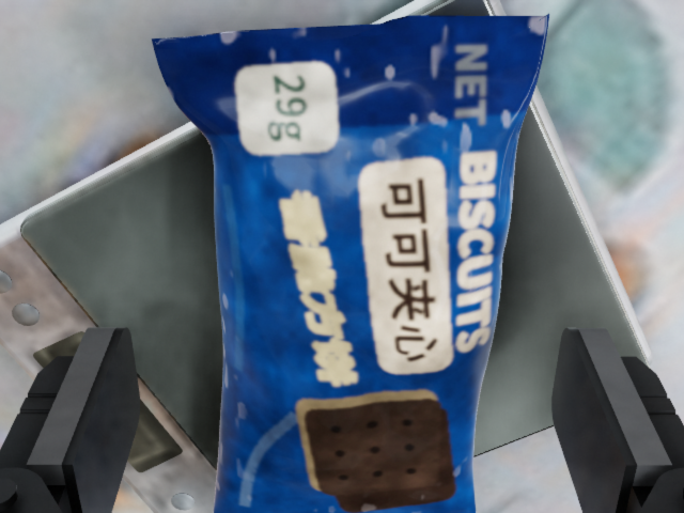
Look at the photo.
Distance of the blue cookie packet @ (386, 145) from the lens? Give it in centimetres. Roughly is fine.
The depth is 14 cm.
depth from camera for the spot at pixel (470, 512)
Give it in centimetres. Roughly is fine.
It's 18 cm away.
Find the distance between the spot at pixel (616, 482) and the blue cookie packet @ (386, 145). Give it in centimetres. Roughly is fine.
It comes to 6 cm.
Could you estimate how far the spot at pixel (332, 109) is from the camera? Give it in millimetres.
I'd estimate 138 mm.
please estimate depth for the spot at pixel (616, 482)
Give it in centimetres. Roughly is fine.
Approximately 13 cm.
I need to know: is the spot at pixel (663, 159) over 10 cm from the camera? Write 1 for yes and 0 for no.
1
